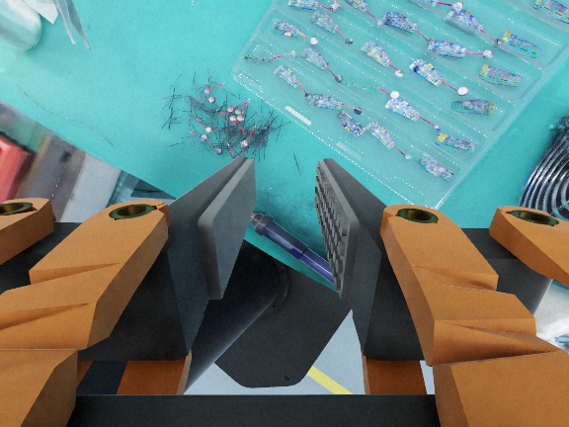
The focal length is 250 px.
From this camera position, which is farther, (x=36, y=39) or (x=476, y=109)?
(x=36, y=39)

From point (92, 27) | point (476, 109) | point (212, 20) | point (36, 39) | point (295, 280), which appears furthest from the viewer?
point (295, 280)

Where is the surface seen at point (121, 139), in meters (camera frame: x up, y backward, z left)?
(0.085, -0.300, 0.187)

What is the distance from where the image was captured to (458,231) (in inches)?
1.35

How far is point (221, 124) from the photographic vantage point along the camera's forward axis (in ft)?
0.86

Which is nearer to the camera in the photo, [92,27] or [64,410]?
[64,410]

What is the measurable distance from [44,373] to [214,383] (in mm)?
1370

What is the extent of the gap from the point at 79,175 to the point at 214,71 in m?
0.52

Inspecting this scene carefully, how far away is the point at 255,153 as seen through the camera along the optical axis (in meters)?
0.25

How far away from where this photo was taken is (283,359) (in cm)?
60.7

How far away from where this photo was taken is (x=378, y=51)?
0.21 metres

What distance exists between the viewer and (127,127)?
0.30 metres

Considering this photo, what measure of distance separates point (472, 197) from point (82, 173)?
73.7cm

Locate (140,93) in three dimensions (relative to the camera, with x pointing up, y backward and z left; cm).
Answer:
(13.5, -29.1, 16.0)

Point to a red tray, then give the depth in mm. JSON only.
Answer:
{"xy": [14, 188], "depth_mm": 508}

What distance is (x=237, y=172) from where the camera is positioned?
0.09 m

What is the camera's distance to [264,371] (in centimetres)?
62.2

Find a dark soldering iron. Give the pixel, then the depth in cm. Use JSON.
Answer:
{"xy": [302, 253], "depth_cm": 22.0}

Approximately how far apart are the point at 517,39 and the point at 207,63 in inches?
10.57

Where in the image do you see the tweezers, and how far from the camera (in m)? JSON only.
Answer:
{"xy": [71, 13], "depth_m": 0.197}
